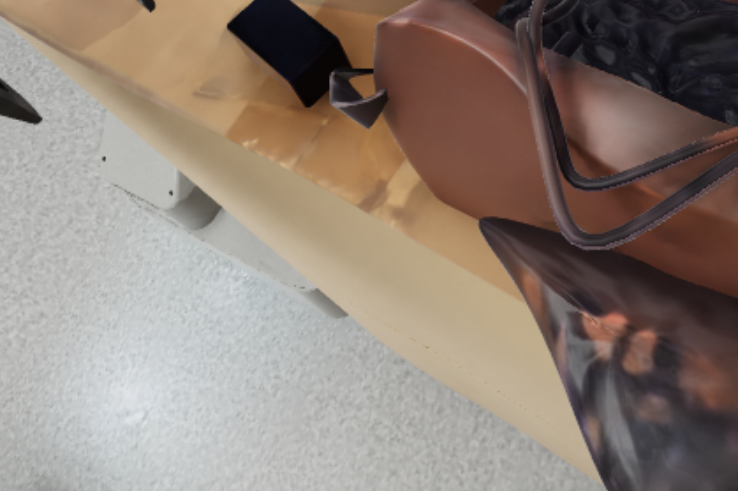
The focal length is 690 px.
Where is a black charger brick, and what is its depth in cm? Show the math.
Position in the image: (280, 50)
Endpoints: (265, 71), (313, 18)
Span in pixels = sqrt((313 - 265)^2 + (71 - 18)^2) = 72 px
Physical span: about 3.8 cm
Distance = focal length * physical span / span in pixels = 690 * 3.8 / 72 = 36.4 cm
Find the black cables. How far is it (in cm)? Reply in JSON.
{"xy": [726, 48], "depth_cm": 27.0}
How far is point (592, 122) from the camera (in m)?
0.204
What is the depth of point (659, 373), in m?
0.207
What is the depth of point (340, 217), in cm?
39.6
